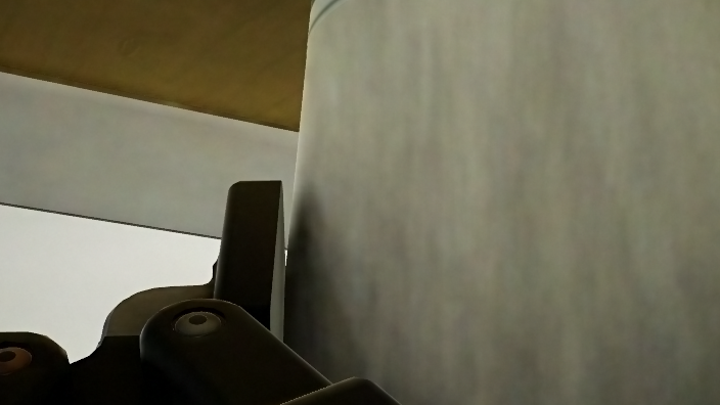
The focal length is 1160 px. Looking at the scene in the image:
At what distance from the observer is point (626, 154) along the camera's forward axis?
0.446ft

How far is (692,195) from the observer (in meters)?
0.136

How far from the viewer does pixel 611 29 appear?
0.467 feet

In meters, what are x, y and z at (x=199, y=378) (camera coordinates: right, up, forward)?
(-0.015, -0.016, 0.107)

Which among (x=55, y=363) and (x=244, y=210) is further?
(x=244, y=210)

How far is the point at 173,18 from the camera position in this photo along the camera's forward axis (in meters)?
0.516

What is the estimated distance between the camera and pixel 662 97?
140mm

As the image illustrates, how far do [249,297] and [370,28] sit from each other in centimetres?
4.4

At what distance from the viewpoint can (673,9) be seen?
14.7 centimetres

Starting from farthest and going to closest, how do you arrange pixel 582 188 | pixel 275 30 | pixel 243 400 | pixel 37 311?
pixel 275 30 > pixel 37 311 > pixel 582 188 > pixel 243 400

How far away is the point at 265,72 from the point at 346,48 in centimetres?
41.2

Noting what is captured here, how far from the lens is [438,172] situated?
0.455 ft

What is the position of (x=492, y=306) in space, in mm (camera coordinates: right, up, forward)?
(15, -12, 130)

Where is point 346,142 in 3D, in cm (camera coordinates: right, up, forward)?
(-0.2, 0.8, 15.0)

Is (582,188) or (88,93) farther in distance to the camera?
(88,93)

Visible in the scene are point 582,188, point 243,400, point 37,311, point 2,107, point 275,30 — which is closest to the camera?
point 243,400

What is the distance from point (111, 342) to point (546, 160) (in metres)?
0.054

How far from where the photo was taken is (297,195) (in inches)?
6.35

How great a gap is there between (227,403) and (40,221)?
0.218 m

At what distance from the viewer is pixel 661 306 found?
129mm

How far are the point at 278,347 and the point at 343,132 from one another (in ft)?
0.150

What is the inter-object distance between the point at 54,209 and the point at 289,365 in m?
0.207

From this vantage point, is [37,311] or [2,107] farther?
[37,311]
